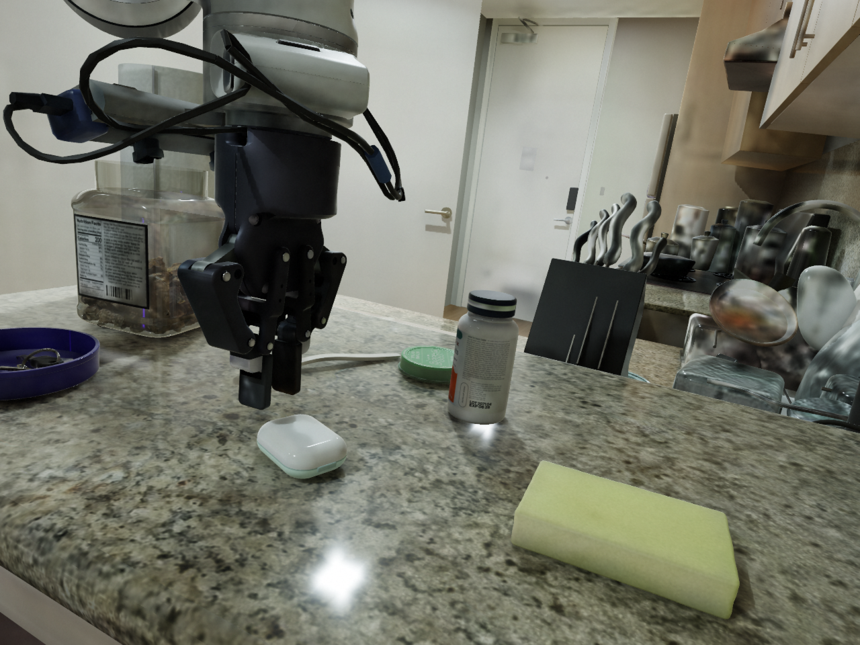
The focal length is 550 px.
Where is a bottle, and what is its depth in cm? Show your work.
Pixel: (478, 392)
Endpoints: (452, 364), (511, 373)
Apparent size = √((511 - 452)² + (373 - 364)²) = 60 px
Real size ≈ 5.0 cm
Depth = focal length × real size / apparent size = 550 × 5.0 / 60 = 45.8 cm
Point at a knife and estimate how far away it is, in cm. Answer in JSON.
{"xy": [615, 247], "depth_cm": 73.9}
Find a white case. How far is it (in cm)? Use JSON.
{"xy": [296, 441], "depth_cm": 34.7}
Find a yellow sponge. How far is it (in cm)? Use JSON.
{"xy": [672, 532], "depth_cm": 29.7}
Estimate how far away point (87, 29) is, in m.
1.776
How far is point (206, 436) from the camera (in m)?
0.383
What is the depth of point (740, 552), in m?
0.323
